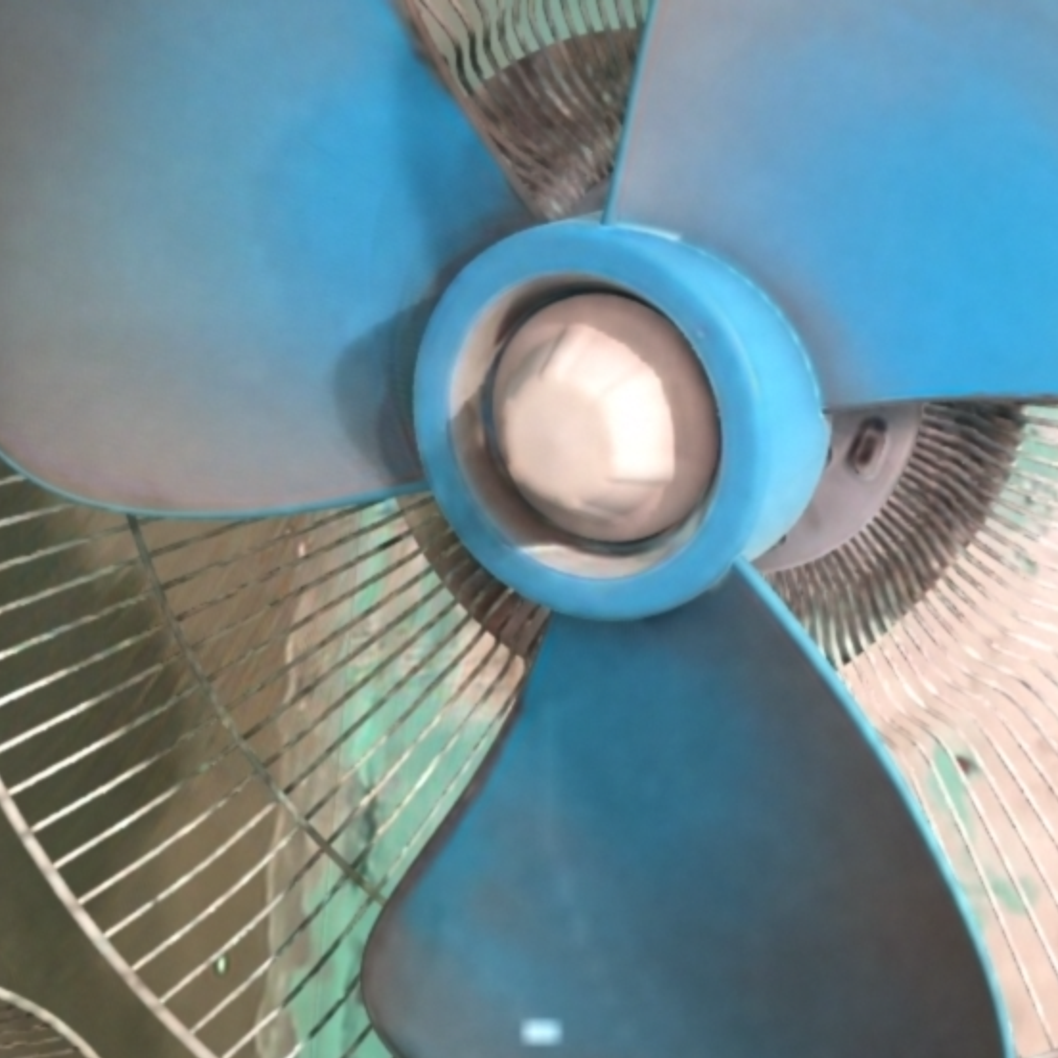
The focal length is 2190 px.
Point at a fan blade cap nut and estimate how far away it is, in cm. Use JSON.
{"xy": [621, 472], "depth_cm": 40.9}
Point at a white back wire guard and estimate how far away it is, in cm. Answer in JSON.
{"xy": [836, 501], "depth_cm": 46.7}
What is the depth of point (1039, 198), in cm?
38.9
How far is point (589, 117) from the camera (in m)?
0.468
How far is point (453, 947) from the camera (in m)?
0.505
